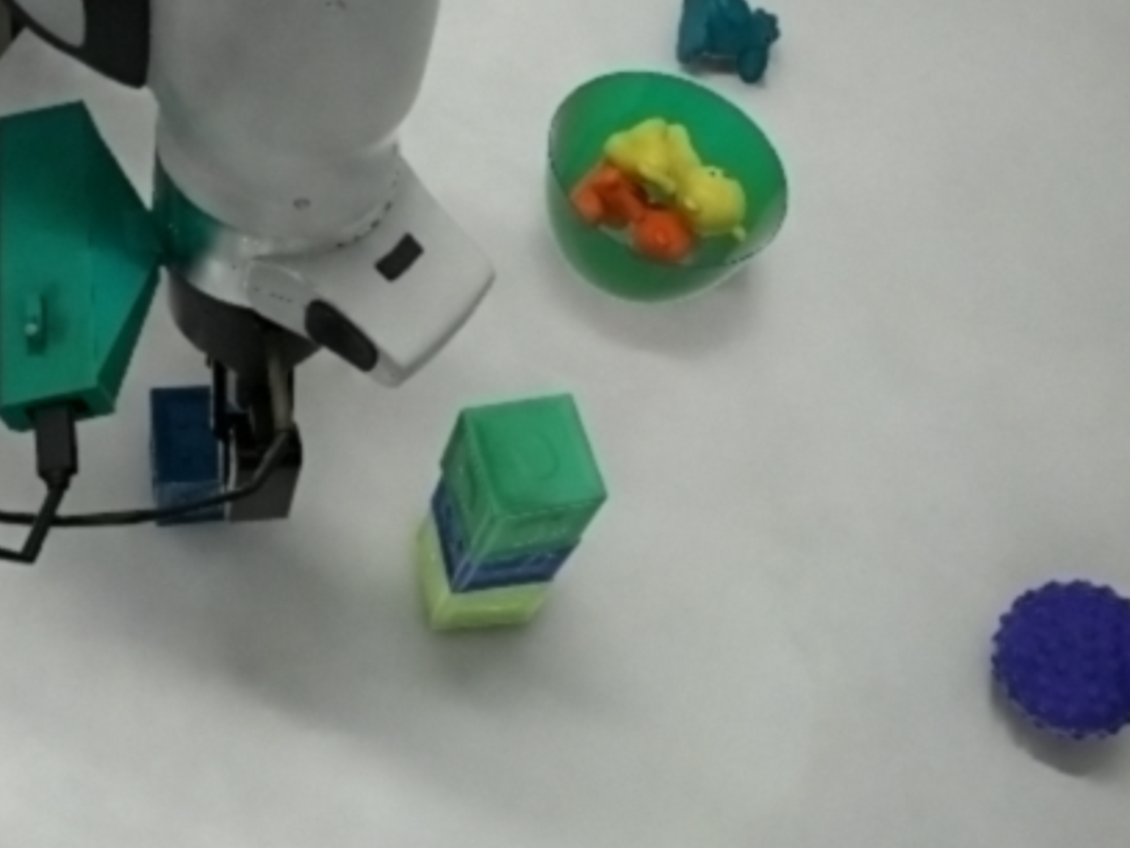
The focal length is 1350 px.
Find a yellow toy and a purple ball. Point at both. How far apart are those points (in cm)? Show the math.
Yellow toy: at (643, 145), depth ≈ 83.2 cm
Purple ball: at (1087, 666), depth ≈ 69.4 cm
Gap in the image plane ≈ 35.7 cm
Depth gap = 83.2 − 69.4 = 13.8 cm
Distance = √(gap in the image plane² + depth gap²) = √(35.7² + 13.8²) = 38.3 cm
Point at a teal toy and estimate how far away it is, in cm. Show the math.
Location: (740, 37)
Edge pixels: (681, 13), (773, 41)
Apparent size = √((773 − 681)² + (41 − 13)²) = 96 px
Actual size ≈ 7.0 cm
Distance = focal length × actual size / apparent size = 1350 × 7.0 / 96 = 98.4 cm
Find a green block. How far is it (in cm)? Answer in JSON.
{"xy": [494, 494], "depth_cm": 57.4}
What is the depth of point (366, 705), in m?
0.679
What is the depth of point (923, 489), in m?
0.826
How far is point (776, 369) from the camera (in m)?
0.851
